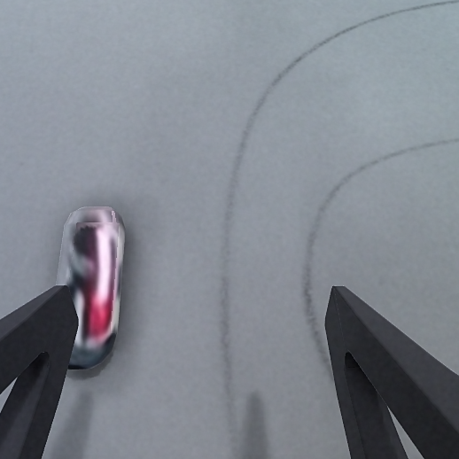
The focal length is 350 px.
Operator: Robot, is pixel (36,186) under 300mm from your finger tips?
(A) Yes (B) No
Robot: (A) Yes
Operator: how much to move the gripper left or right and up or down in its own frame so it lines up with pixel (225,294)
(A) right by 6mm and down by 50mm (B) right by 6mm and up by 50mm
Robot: (A) right by 6mm and down by 50mm
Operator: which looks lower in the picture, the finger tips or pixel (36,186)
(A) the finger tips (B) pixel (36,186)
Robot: (A) the finger tips
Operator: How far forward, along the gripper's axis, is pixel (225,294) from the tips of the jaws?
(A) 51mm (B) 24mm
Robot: (A) 51mm
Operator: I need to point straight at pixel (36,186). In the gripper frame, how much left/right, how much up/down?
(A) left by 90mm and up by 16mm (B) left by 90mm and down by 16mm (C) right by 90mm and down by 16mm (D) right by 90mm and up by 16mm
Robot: (B) left by 90mm and down by 16mm
